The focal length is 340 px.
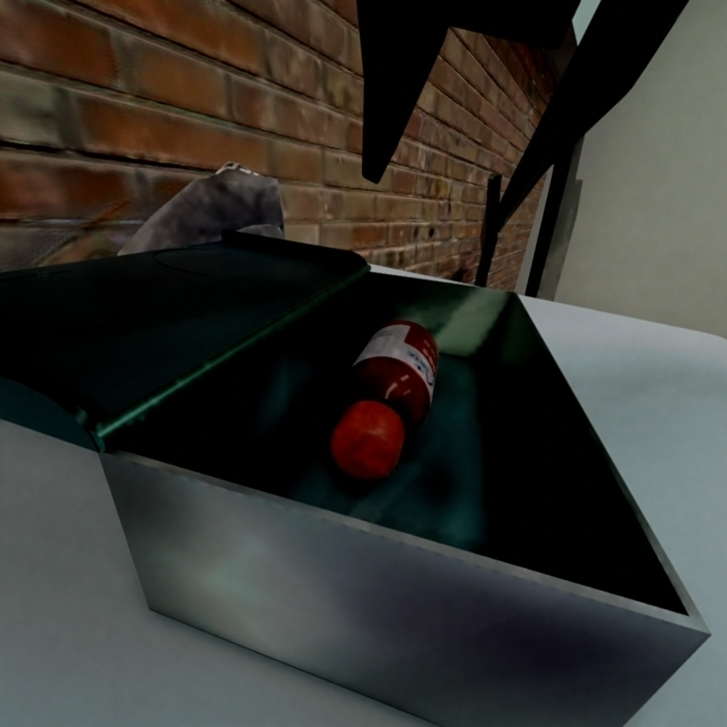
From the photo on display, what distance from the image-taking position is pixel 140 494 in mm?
80

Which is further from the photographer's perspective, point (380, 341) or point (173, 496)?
point (380, 341)

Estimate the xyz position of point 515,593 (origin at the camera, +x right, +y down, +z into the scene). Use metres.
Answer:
(0.027, 0.041, 0.061)

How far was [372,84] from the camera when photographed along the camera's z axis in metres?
0.133

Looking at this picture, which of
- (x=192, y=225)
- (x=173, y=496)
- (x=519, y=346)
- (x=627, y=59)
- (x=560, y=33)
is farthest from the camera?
(x=192, y=225)

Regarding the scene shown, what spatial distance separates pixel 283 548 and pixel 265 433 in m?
0.086

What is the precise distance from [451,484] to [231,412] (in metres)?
0.103

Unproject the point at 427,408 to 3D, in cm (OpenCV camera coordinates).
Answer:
(3.1, 2.2, 16.8)

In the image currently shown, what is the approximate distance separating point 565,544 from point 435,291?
0.687 feet

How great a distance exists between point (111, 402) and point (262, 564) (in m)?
0.057

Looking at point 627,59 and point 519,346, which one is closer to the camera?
point 627,59

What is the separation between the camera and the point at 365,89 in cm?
13.5

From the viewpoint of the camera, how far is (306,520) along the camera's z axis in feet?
0.222

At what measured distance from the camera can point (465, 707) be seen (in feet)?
0.262

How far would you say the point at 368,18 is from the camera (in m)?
0.122

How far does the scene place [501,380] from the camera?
242 millimetres

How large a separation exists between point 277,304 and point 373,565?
0.136 m

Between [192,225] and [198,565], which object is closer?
[198,565]

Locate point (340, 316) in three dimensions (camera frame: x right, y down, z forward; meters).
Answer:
(-0.016, -0.031, 0.231)

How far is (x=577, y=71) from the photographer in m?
0.105

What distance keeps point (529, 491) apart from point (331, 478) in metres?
0.084

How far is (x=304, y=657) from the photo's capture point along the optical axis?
91 millimetres

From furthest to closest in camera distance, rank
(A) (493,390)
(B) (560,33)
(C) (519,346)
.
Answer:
1. (A) (493,390)
2. (C) (519,346)
3. (B) (560,33)
